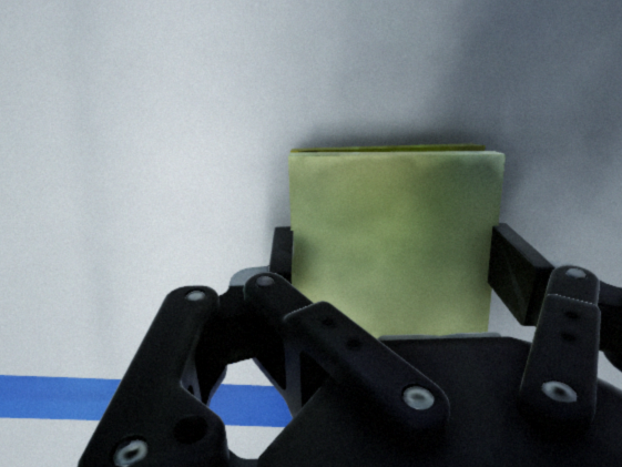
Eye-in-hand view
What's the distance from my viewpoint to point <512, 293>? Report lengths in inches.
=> That's 5.7 in.
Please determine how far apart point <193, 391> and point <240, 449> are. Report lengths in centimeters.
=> It's about 14.0 cm.
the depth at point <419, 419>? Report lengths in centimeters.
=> Point <419, 419> sits about 7.2 cm away.
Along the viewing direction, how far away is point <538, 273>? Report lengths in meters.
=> Approximately 0.129 m.
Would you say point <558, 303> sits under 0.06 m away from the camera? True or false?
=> False
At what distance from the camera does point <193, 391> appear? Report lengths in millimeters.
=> I'd estimate 99 mm.
